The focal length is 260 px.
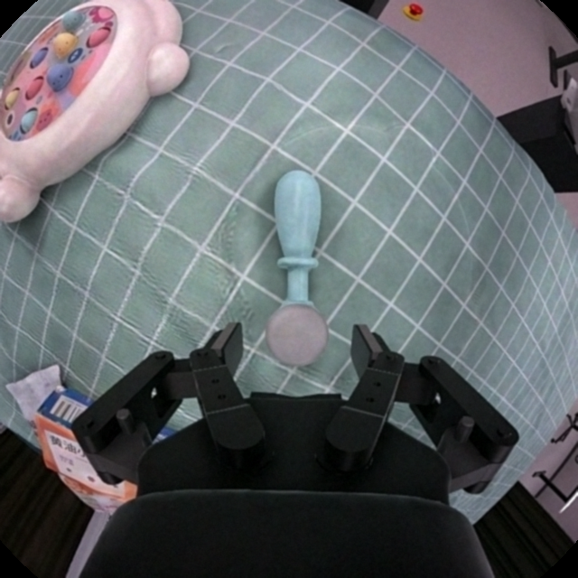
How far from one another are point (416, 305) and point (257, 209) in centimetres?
16.0

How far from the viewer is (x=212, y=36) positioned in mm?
151

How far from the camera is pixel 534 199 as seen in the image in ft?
0.683

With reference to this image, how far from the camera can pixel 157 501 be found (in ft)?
0.077

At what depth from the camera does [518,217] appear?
21.3cm

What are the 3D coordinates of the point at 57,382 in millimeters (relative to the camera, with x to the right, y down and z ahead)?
(-247, 100, 192)

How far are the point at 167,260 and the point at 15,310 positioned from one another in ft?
0.675

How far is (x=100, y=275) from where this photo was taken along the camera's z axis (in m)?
0.185

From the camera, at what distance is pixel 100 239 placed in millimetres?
180

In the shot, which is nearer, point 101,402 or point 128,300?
point 101,402

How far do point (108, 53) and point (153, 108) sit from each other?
0.065m

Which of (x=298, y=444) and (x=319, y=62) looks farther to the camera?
(x=319, y=62)

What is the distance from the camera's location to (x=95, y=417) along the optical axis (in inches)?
2.34

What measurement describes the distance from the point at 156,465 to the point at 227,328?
0.091m

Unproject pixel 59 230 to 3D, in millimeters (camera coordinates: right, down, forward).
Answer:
(-205, -52, 168)

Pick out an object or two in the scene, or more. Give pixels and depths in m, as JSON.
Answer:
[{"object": "blue toy hammer", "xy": [291, 323], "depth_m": 0.136}]

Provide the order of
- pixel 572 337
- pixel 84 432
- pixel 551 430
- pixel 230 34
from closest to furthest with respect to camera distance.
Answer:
pixel 84 432 < pixel 230 34 < pixel 572 337 < pixel 551 430

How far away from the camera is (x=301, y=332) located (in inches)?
5.33
